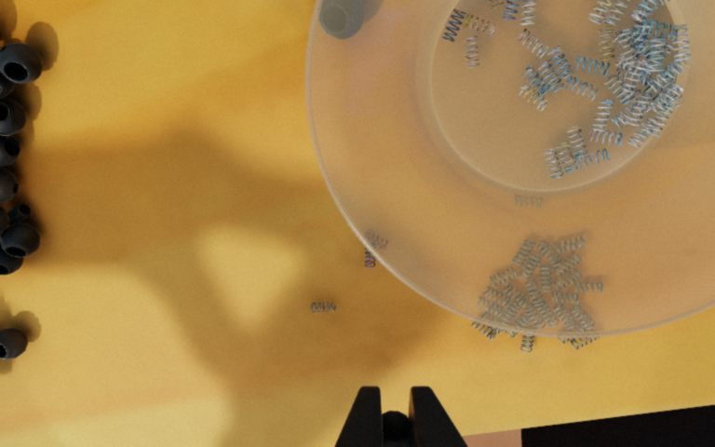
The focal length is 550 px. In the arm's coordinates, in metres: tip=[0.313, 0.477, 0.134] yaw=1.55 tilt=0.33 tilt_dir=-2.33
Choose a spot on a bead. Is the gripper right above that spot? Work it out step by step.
Bead: at (22, 58)
Going straight down, the gripper lands at: (429, 271)
Offset right in the picture ≈ -0.189 m
Offset up in the picture ≈ 0.060 m
Picture right, in the arm's axes = (cos(yaw), sin(yaw)) = (cos(1.55), sin(1.55)) = (0.021, 1.000)
Picture up, in the arm's axes = (-sin(yaw), cos(yaw)) = (-1.000, 0.021)
Move = offset right · picture right + offset up · picture up = -0.189 · (0.021, 1.000) + 0.060 · (-1.000, 0.021) = (-0.064, -0.188) m
Target = tip + move = (0.313, 0.477) + (-0.064, -0.188) = (0.249, 0.289) m
Distance to move = √((-0.064)² + (-0.188)²) = 0.199 m
Lined up (within 0.02 m)? 0.199 ≥ 0.02, so no
